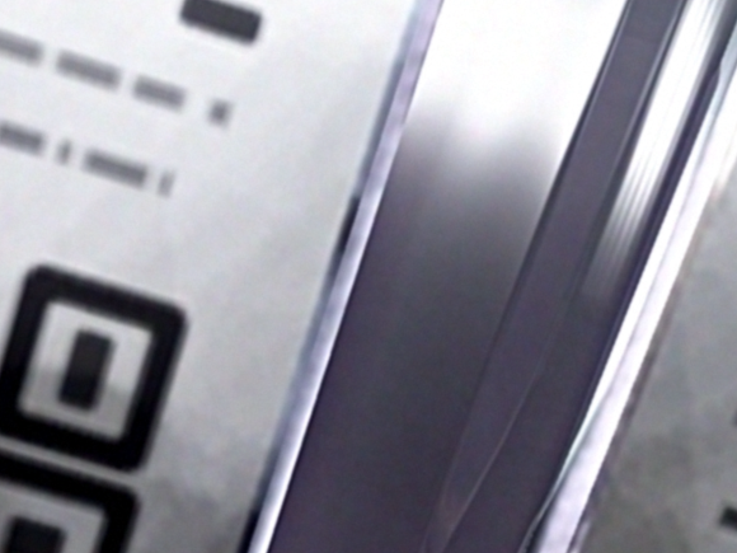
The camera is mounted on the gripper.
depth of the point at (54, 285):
14cm
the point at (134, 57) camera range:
14cm
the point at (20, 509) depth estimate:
14cm
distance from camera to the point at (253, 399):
14cm
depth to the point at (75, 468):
14cm
